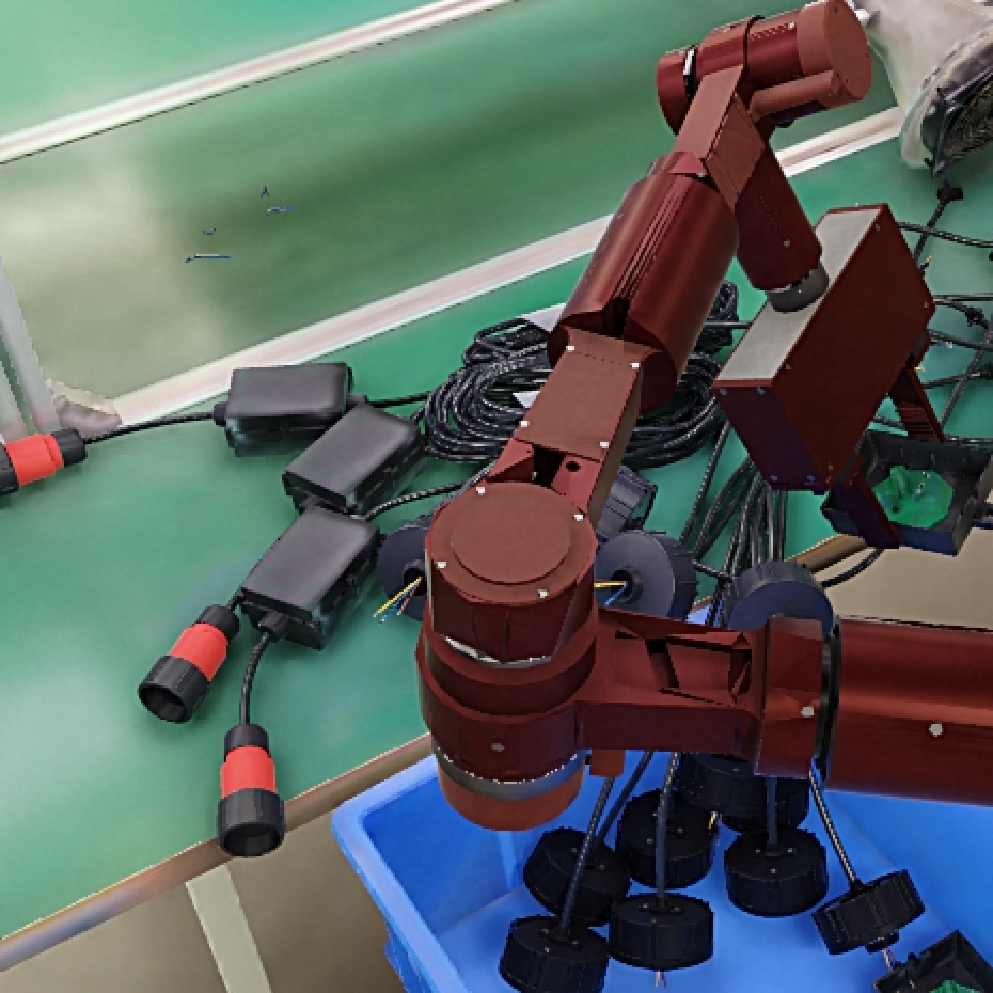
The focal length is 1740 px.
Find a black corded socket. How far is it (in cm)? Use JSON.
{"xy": [759, 878], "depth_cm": 116.8}
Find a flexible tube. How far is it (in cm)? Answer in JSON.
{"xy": [936, 60], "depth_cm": 146.8}
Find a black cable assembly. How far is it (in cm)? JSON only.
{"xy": [336, 558], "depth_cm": 117.8}
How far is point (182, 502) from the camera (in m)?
1.284
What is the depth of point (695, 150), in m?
0.843
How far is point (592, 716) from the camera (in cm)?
69.9
